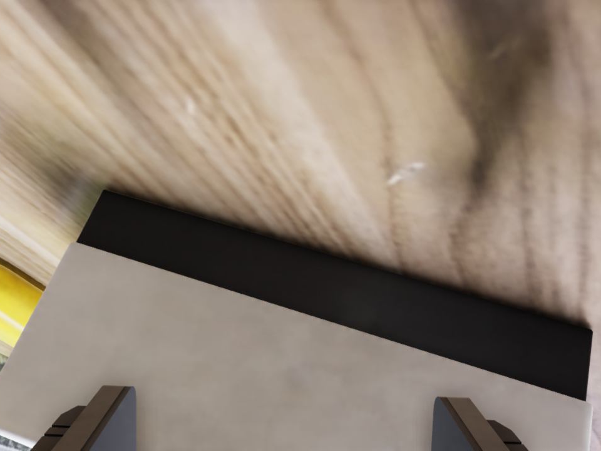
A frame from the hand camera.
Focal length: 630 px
Where along the depth axis is the yellow banana at (x=2, y=312), counting from the camera in centimeters? About 32.2 cm
Does the surface at (x=496, y=188) sit beyond the 11 cm mark from the camera? Yes
distance camera the surface at (x=380, y=15)
I need it in centimeters. About 11.1 cm
